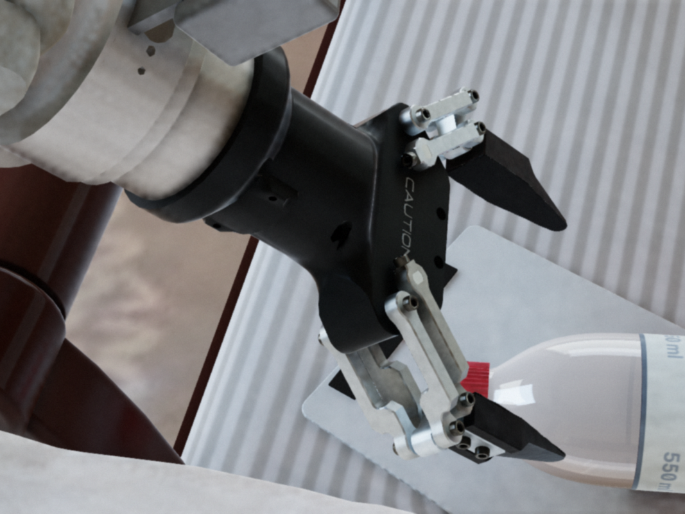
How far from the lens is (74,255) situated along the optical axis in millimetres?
596

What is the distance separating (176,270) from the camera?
1.319 m

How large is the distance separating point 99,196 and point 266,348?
14.6 centimetres

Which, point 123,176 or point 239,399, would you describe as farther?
point 239,399

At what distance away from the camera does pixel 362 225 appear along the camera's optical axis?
53.6cm

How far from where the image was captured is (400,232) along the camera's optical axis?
55.7cm

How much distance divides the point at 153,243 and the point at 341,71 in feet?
1.737

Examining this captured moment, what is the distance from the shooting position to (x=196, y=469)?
515 millimetres

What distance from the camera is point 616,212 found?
77.0 centimetres

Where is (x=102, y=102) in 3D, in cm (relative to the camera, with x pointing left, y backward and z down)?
(6.8, -46.4, -4.4)

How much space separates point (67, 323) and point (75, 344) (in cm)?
2.2

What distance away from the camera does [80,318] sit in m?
1.293

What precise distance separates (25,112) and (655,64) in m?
0.434

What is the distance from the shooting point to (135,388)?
1.251 metres

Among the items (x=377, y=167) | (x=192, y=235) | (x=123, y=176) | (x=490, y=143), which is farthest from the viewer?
(x=192, y=235)

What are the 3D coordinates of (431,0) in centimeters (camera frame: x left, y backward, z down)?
(-4.7, -86.3, -13.6)

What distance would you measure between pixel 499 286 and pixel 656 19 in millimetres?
196

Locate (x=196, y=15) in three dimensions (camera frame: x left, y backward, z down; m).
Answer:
(0.040, -0.444, -0.066)

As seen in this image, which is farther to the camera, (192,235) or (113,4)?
(192,235)

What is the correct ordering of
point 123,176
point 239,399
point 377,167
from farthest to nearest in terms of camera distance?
point 239,399
point 377,167
point 123,176

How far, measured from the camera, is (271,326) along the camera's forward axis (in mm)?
738

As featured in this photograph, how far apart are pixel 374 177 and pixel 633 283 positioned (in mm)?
243
